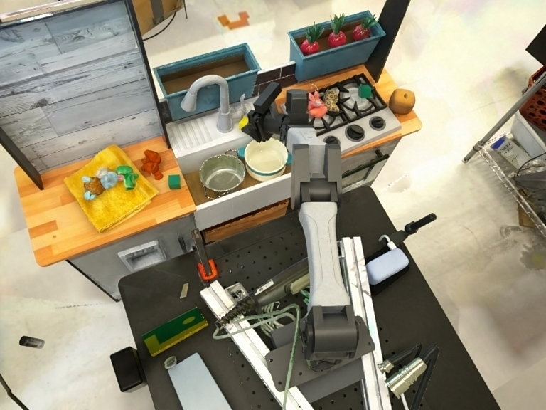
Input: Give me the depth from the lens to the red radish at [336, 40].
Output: Roughly 1.17 meters.
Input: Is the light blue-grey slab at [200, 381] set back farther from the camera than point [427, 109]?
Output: no
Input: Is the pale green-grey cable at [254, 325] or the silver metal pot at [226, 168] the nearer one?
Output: That's the pale green-grey cable.
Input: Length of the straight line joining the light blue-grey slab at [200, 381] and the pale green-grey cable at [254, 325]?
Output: Estimated: 0.17 meters.
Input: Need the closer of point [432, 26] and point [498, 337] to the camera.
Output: Point [498, 337], it seems.
